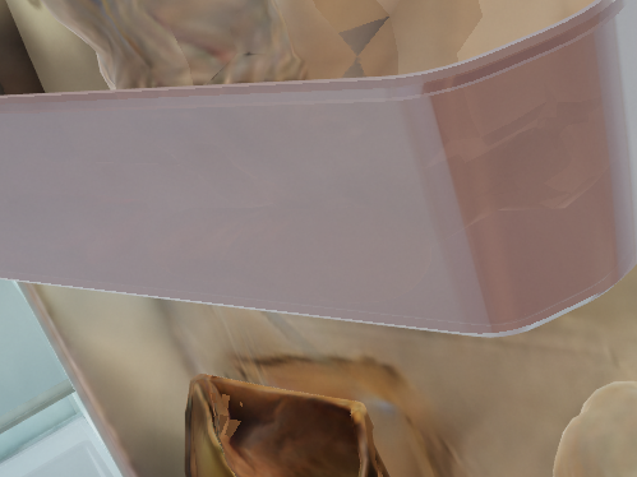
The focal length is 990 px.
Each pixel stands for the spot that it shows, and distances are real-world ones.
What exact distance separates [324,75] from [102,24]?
0.09 metres

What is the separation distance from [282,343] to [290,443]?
5.7cm

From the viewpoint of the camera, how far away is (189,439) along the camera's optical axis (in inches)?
23.77

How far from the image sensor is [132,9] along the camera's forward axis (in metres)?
0.31

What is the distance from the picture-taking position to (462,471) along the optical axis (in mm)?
552

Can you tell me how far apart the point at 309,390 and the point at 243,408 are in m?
0.04

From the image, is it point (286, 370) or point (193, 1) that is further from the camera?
point (286, 370)

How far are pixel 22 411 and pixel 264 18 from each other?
0.65 meters

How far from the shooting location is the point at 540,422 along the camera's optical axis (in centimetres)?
49.5

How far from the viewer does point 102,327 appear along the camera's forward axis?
59.3 centimetres

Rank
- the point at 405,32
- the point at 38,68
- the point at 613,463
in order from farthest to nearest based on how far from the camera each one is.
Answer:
the point at 38,68, the point at 613,463, the point at 405,32

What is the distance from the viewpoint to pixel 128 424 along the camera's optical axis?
61.4 cm

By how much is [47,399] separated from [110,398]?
29.7 centimetres

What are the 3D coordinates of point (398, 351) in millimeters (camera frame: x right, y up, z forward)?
(43, -60, 525)

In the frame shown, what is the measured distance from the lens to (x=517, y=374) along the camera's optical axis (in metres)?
0.48

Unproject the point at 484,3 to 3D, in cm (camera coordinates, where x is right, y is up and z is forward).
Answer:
(4.1, 5.9, 24.6)

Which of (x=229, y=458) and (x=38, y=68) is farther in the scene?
(x=229, y=458)

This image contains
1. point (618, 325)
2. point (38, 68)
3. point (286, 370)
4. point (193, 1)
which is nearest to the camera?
point (193, 1)

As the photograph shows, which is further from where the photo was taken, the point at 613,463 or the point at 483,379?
the point at 483,379

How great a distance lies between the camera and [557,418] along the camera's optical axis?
487 millimetres

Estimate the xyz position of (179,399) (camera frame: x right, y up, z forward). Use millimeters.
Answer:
(-89, -103, 643)

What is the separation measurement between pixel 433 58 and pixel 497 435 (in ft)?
1.00

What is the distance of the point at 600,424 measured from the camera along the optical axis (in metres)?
0.41
